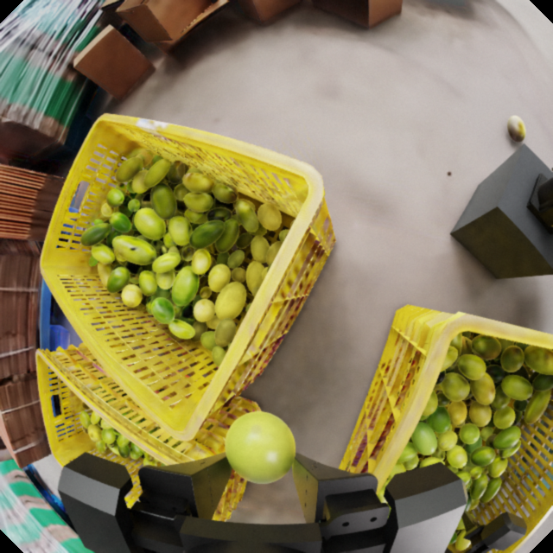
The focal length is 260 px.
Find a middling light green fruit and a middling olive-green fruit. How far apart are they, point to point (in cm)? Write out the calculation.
Middling light green fruit: pixel (162, 168), depth ≈ 42.4 cm
Middling olive-green fruit: pixel (228, 332), depth ≈ 45.3 cm
Offset in the image plane ≈ 33.1 cm
Depth offset = 45.3 - 42.4 = 2.9 cm
Distance = sqrt(offset in the image plane^2 + depth offset^2) = sqrt(33.1^2 + 2.9^2) = 33.2 cm
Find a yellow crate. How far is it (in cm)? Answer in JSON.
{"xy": [253, 348], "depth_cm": 30.2}
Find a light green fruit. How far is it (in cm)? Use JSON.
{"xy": [271, 443], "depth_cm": 11.7}
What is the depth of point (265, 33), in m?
0.555
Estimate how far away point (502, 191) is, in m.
0.243
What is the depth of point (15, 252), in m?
0.497
